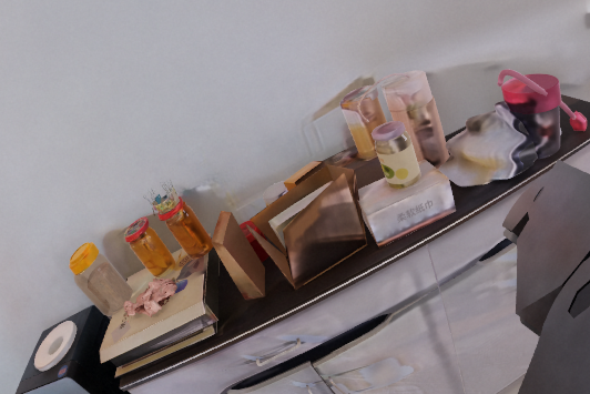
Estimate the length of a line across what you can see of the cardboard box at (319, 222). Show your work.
Real size ≈ 21.6 cm
Edges: (269, 256), (359, 197)
Apparent size = √((359 − 269)² + (256 − 197)²) = 108 px
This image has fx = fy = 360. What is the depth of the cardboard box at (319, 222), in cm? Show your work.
Distance = focal length × real size / apparent size = 360 × 21.6 / 108 = 72.0 cm
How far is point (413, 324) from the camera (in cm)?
79.1
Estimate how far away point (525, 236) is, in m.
0.073
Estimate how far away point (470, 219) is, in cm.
71.5
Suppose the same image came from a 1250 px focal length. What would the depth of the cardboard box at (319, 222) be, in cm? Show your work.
Distance = focal length × real size / apparent size = 1250 × 21.6 / 108 = 250.0 cm
